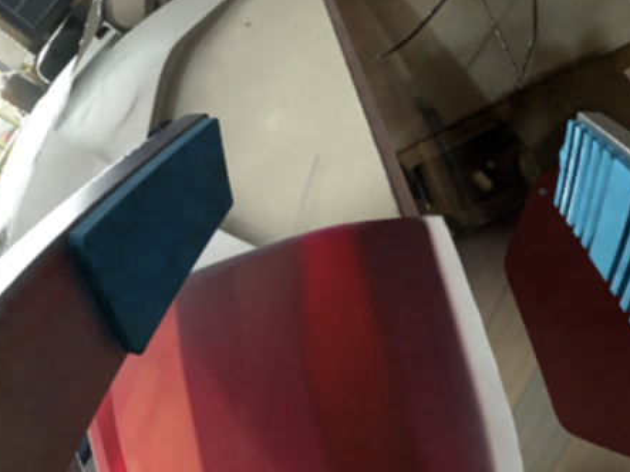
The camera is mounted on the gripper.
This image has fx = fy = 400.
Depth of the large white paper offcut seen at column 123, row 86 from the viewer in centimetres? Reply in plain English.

About 26.4 centimeters.

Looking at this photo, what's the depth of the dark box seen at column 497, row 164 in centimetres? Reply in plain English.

Roughly 80.3 centimeters from the viewpoint.

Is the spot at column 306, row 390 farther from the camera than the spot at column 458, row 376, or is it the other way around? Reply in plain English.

The farther one is the spot at column 306, row 390.

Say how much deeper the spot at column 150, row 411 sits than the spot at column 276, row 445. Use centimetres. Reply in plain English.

Around 3.5 centimeters deeper.

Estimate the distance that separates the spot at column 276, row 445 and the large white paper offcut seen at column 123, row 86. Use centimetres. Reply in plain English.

I'd say 26.4 centimeters.

